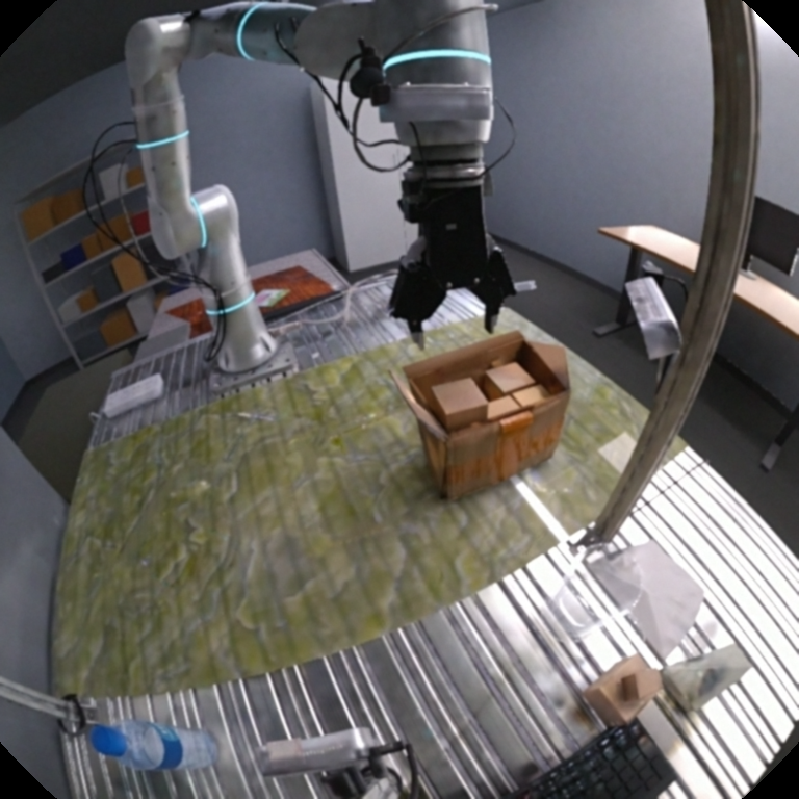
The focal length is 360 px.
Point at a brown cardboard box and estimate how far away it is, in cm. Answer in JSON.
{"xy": [504, 442], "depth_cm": 48.7}
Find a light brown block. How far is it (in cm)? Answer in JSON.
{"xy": [466, 400], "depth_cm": 45.3}
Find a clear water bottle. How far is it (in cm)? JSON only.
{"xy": [200, 747], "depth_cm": 22.8}
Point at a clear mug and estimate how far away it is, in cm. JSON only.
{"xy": [600, 568], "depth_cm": 34.5}
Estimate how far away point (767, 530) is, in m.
0.37
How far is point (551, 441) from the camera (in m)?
0.53
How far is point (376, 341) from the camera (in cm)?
91.6
